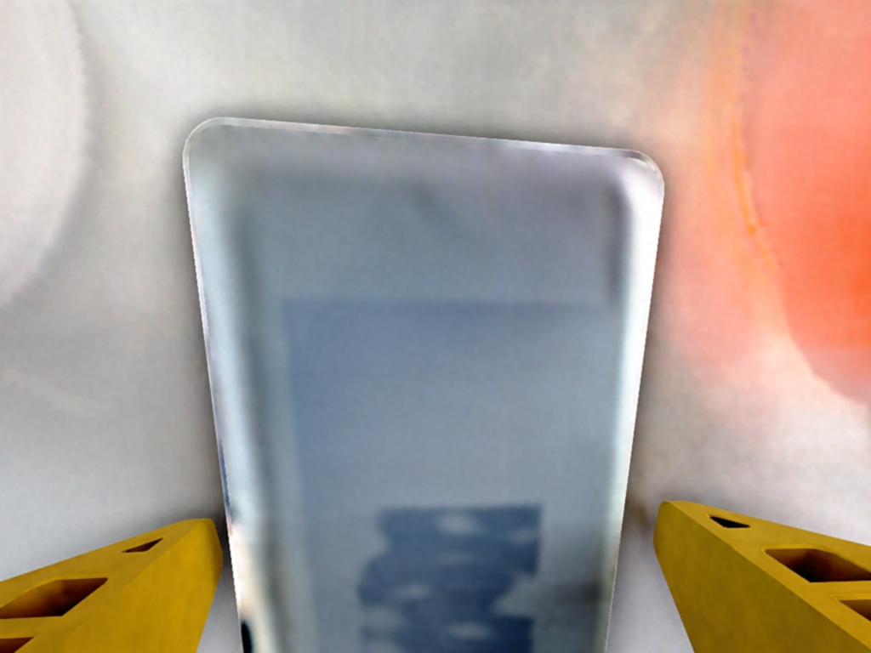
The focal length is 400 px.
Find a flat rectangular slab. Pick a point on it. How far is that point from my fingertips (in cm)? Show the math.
Where the fingertips would meet: pixel (439, 523), depth ≈ 8.9 cm
Flat rectangular slab: pixel (498, 454), depth ≈ 7.6 cm
Forward = object depth − fingertip depth = 7.6 − 8.9 = -1.3 cm
Right of the fingertips ≈ 1.1 cm
Down from the fingertips ≈ -1.9 cm
Total distance = √(forward² + right² + down²) = √((-1.3)² + 1.1² + (-1.9)²) = 2.6 cm
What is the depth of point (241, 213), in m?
0.068
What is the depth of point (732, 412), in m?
0.088
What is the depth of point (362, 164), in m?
0.066
